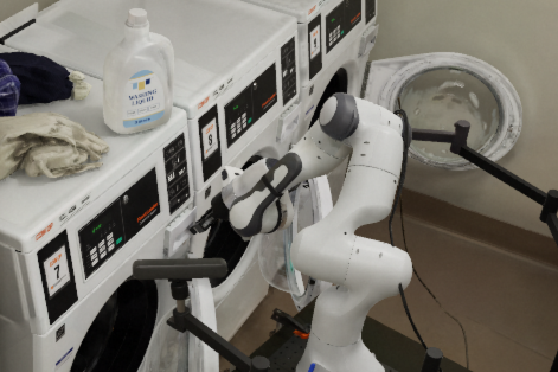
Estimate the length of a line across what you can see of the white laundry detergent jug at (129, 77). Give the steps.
Physical size ≈ 17.5 cm
Opposite edges: (103, 77), (174, 77)
Size in pixels = 174 - 103 = 71 px
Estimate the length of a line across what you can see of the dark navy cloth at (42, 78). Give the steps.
Physical size ≈ 12.2 cm
Opposite edges: (42, 55), (44, 104)
Size in pixels = √((44 - 42)² + (104 - 55)²) = 49 px
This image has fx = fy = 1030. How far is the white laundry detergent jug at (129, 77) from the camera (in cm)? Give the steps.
Distance from the camera = focal length × physical size / size in pixels = 1030 × 17.5 / 71 = 253.9 cm
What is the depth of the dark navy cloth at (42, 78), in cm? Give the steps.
Distance from the camera = focal length × physical size / size in pixels = 1030 × 12.2 / 49 = 256.4 cm
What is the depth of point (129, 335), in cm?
294.6
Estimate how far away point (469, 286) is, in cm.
398.4
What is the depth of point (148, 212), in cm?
257.8
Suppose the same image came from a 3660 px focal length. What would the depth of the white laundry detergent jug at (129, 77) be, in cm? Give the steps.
Distance from the camera = focal length × physical size / size in pixels = 3660 × 17.5 / 71 = 902.1 cm
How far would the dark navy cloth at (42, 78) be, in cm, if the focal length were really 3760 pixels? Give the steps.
Distance from the camera = focal length × physical size / size in pixels = 3760 × 12.2 / 49 = 936.2 cm
